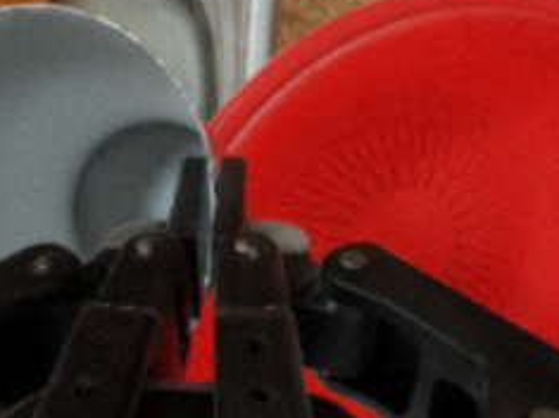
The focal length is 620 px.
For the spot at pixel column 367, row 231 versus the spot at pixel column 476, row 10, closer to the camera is the spot at pixel column 476, row 10.
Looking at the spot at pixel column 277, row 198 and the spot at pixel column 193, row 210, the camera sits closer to the spot at pixel column 193, row 210.
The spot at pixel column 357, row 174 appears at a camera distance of 49.3 cm.
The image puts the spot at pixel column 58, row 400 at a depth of 7.3 cm.
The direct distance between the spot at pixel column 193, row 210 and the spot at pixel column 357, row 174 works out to 37.5 cm.
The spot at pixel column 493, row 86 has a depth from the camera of 45.9 cm.
